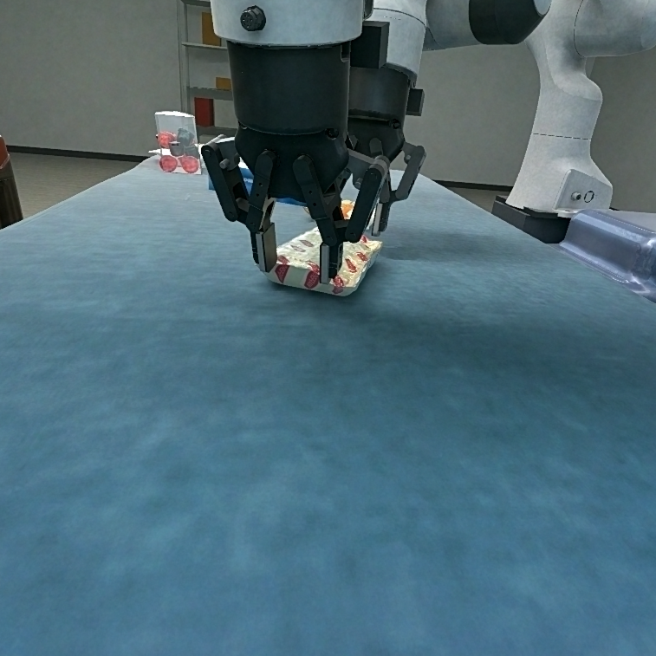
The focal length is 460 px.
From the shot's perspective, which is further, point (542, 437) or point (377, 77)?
point (377, 77)

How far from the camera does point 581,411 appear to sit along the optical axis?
29.0 centimetres

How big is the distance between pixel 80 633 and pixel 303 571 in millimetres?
75

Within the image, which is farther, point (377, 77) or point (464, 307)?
point (377, 77)

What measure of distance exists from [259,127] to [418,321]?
198 millimetres

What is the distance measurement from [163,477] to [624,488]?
0.734ft

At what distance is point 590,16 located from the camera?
78.7cm

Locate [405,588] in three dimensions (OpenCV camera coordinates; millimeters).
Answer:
(29, 97, 172)

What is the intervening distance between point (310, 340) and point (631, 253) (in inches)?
24.53

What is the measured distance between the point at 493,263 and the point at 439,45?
26.3 centimetres

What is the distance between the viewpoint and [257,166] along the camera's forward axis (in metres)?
0.32

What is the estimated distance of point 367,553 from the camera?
184 mm

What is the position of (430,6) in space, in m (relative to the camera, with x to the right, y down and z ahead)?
(0.111, -0.350, 0.505)

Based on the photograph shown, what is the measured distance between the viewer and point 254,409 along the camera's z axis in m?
0.26

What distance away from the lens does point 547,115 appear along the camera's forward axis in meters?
0.88

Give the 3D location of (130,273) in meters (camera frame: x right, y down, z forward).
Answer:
(-0.184, -0.051, 0.433)

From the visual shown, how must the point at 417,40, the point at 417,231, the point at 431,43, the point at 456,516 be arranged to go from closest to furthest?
the point at 456,516, the point at 417,40, the point at 431,43, the point at 417,231

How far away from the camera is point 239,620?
0.512ft

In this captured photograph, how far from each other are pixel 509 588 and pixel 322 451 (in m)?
0.10

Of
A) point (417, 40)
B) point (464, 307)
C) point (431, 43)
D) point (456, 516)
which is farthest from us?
point (431, 43)

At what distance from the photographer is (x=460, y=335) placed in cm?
37.5

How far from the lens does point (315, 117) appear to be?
280mm

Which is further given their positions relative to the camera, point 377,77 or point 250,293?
point 377,77
